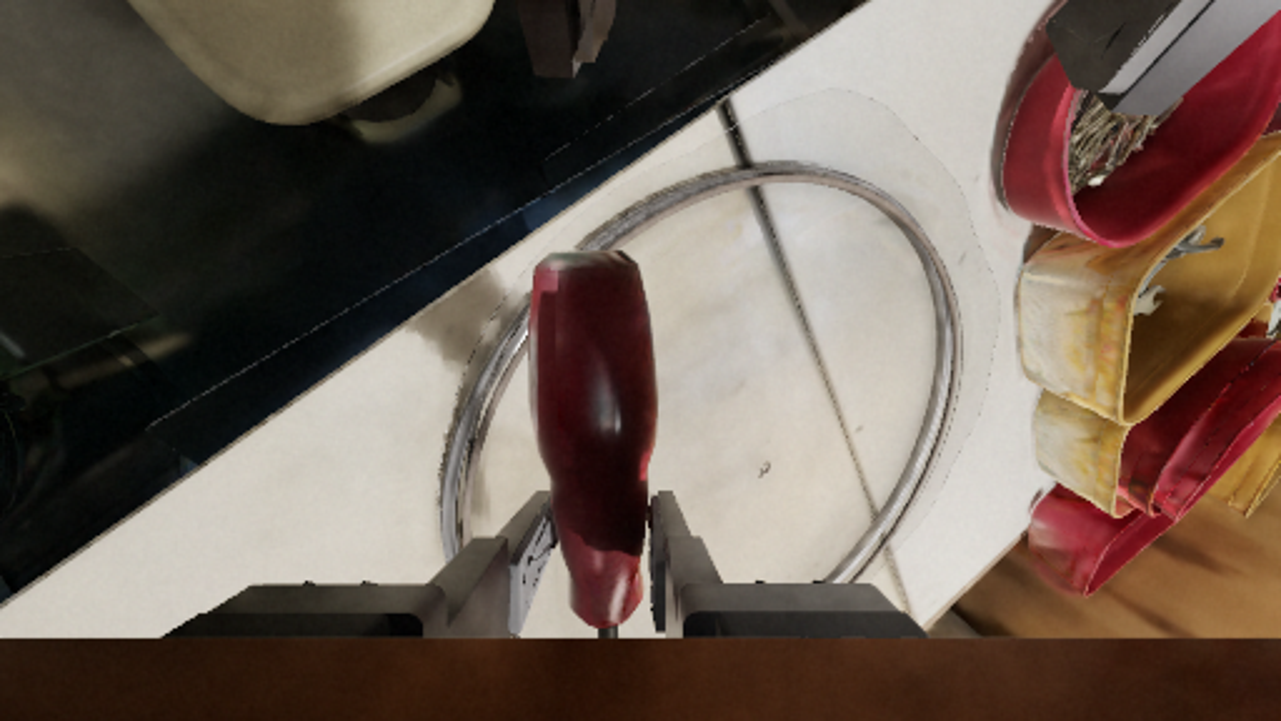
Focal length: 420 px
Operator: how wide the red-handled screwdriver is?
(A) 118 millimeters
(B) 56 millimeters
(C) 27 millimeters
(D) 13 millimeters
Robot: (C)
